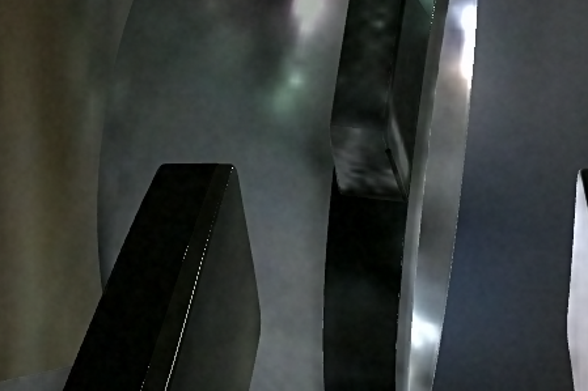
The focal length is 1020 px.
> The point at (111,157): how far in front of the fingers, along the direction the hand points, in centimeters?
6.7 cm
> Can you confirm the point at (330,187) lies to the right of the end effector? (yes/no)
no
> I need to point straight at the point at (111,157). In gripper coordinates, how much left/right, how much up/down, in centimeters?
left 5.4 cm, down 3.2 cm
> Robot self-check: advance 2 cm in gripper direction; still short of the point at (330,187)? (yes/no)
yes
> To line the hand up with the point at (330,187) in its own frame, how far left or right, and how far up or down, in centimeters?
left 1.5 cm, down 3.3 cm
